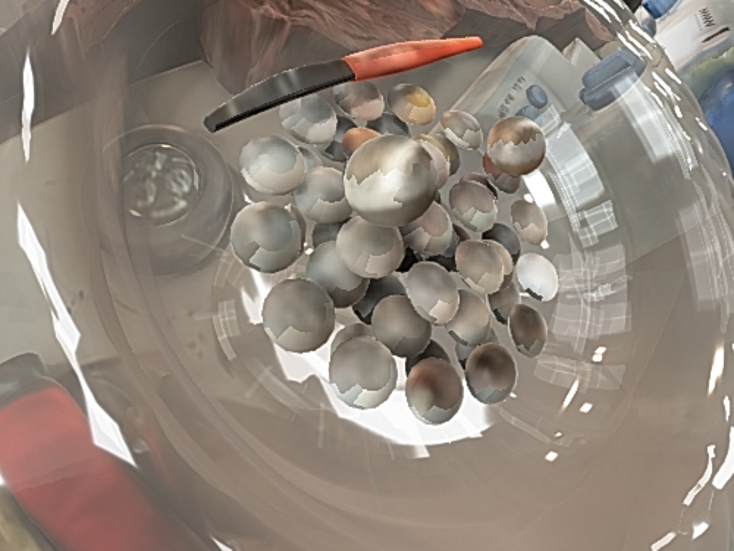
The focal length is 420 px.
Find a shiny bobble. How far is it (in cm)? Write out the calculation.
Pixel: (395, 197)
Opposite edges: (357, 214), (423, 147)
Apparent span = sqrt((423 - 357)^2 + (214 - 147)^2) = 94 px
Actual span ≈ 1.9 cm
Depth = focal length * actual span / apparent span = 420 * 1.9 / 94 = 8.5 cm
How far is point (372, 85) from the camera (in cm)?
11.9
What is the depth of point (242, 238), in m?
0.09
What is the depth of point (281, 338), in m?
0.09
